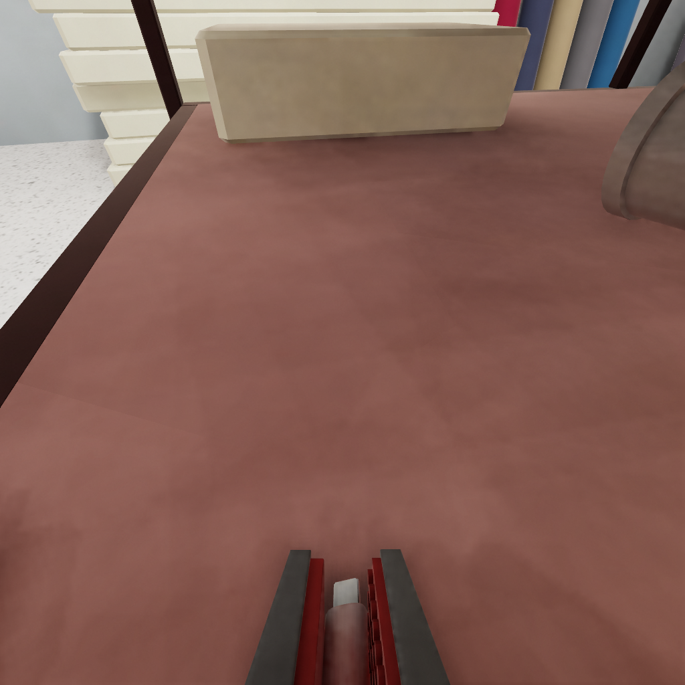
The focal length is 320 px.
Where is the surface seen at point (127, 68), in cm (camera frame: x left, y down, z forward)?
(86.0, -109.5, 127.3)

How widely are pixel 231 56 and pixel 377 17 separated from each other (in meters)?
1.53

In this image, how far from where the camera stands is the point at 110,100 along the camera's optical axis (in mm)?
1378

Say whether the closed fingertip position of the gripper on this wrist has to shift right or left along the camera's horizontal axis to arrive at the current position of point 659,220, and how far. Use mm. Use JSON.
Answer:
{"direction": "right", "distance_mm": 211}

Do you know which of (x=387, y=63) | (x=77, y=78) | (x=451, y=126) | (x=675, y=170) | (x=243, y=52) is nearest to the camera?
(x=675, y=170)

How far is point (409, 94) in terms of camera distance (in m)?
0.40

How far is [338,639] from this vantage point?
68 millimetres

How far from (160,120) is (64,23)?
37.5 cm

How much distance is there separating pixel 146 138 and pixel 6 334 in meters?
1.77

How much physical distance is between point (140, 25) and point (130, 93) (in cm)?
121.9

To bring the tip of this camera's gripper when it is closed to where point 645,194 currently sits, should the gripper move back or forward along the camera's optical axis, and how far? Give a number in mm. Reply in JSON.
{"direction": "forward", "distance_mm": 134}

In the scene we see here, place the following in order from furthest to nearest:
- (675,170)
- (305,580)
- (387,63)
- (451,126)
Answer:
(451,126) > (387,63) > (675,170) > (305,580)

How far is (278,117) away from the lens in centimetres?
38.9

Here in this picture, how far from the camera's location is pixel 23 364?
156 mm

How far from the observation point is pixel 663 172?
0.19 metres

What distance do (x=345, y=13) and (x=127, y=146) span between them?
3.682ft

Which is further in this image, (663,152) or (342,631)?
(663,152)

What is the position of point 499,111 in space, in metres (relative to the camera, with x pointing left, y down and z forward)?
(-0.210, -0.310, 0.427)

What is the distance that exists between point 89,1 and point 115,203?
5.247 ft

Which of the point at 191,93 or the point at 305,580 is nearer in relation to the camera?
the point at 305,580

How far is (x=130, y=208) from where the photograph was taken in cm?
27.8

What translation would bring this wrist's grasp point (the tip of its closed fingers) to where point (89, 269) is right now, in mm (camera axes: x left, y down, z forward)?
(169, -107, 143)

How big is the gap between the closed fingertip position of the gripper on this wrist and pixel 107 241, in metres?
0.28

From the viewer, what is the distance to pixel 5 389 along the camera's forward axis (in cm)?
14.5

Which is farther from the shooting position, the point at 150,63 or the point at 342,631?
the point at 150,63

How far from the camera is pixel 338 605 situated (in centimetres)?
7.5

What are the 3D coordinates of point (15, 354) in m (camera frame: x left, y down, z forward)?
(0.164, 0.006, 0.160)
